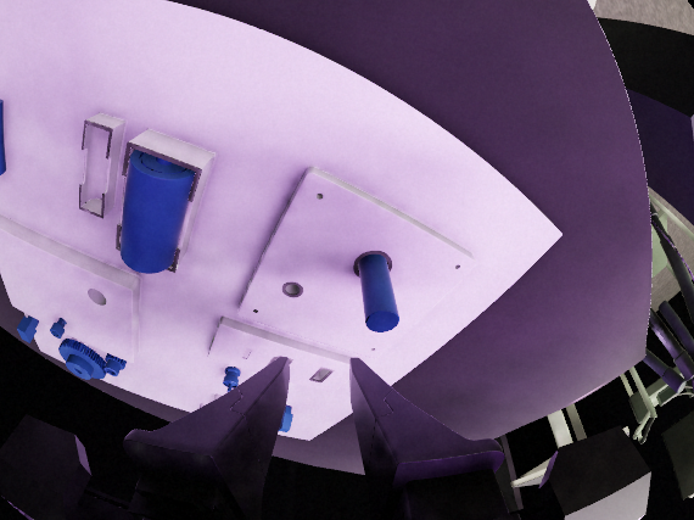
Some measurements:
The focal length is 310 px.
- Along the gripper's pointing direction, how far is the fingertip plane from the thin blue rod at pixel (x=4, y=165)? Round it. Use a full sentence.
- Projected onto the approach axis, the distance from the fingertips to the thin blue rod at pixel (x=4, y=165) comes to 2 cm.
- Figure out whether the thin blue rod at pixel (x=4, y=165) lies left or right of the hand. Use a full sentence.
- From the hand's current position, the thin blue rod at pixel (x=4, y=165) is to the left.
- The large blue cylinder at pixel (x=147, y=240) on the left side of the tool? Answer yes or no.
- yes
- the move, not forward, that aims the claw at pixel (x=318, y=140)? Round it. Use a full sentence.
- Getting the TCP in line with pixel (x=318, y=140) takes 0 cm to the left and 9 cm up.
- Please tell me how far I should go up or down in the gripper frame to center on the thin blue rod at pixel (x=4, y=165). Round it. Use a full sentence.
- Seen from the wrist camera, the thin blue rod at pixel (x=4, y=165) sits off the gripper axis vertically, at 11 cm up.
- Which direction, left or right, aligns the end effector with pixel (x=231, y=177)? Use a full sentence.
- To reach pixel (x=231, y=177), the hand has to go left.
